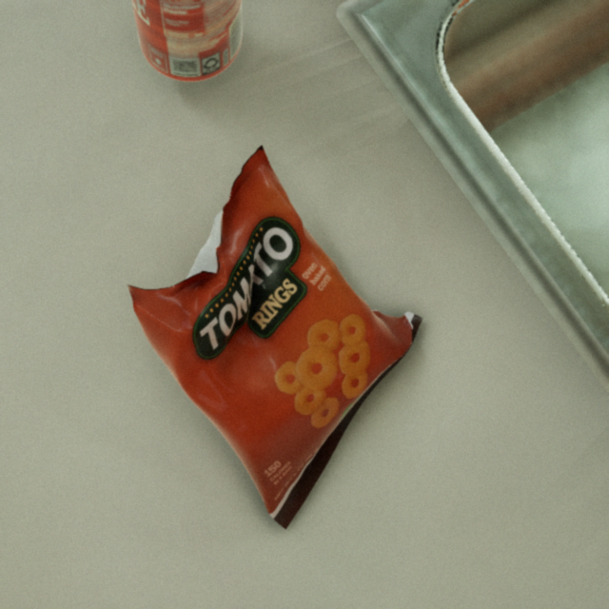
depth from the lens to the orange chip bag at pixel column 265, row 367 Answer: Around 24.4 inches.
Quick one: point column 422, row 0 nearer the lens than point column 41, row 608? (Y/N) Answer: N
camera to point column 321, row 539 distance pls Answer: Looks like 25.4 inches.
